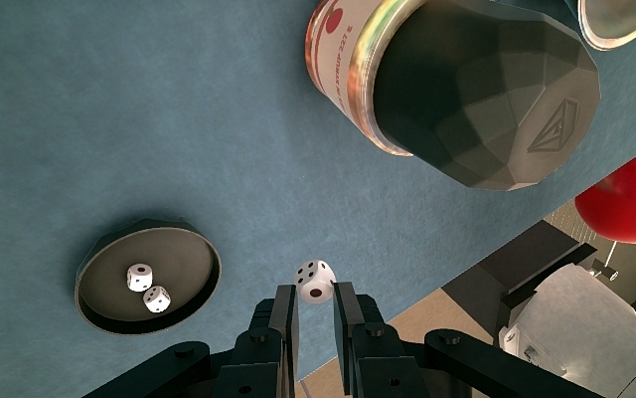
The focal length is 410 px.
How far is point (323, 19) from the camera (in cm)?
21.6
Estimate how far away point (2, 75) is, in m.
0.175
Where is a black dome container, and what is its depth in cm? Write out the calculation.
Position in the image: (458, 87)
Edge pixels: (393, 35), (579, 142)
Apparent size = sqrt((579 - 393)**2 + (142 - 35)**2) = 215 px
True size ~ 8.6 cm
Depth = focal length * true size / apparent size = 410 * 8.6 / 215 = 16.4 cm
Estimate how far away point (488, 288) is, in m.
0.610
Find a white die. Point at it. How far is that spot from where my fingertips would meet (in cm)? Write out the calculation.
Where the fingertips would meet: pixel (316, 316), depth ~ 14.8 cm
White die: pixel (312, 275), depth ~ 14.7 cm
Forward = object depth - fingertip depth = 14.7 - 14.8 = -0.1 cm
Right of the fingertips ~ -0.1 cm
Down from the fingertips ~ -1.5 cm
Total distance = sqrt(forward**2 + right**2 + down**2) = sqrt((-0.1)**2 + (-0.1)**2 + (-1.5)**2) = 1.5 cm
